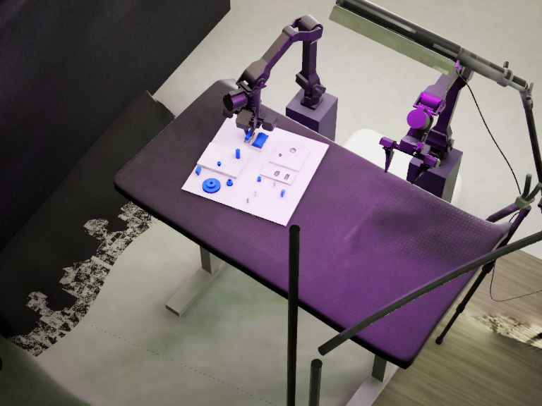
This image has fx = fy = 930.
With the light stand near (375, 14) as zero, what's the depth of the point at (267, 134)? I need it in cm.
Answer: 83 centimeters.
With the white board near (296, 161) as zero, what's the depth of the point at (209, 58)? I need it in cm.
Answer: 140 centimeters.
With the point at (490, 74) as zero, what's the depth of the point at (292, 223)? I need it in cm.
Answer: 55 centimeters.
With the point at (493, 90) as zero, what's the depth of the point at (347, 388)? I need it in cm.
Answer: -94 centimeters.
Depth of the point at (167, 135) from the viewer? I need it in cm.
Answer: 331 centimeters.
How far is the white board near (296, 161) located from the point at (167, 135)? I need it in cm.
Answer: 47 centimeters.
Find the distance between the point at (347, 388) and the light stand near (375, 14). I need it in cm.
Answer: 160 centimeters.
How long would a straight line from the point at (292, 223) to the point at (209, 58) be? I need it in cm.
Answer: 177 centimeters.
